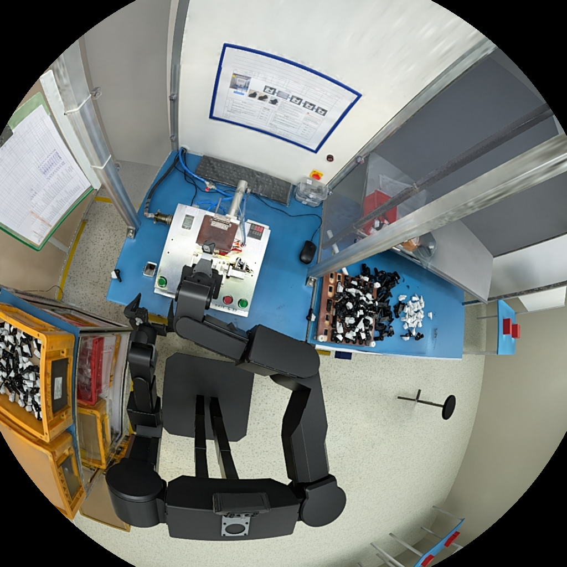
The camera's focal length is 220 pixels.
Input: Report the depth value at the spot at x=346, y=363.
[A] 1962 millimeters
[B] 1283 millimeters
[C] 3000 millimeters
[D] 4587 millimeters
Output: [A] 1962 millimeters
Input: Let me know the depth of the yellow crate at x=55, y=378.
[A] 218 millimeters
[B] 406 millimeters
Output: [B] 406 millimeters
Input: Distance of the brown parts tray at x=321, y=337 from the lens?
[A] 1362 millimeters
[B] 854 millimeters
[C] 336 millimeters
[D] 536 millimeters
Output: [B] 854 millimeters
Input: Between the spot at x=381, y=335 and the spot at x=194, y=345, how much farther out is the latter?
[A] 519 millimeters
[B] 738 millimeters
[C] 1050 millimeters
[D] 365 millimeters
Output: [A] 519 millimeters
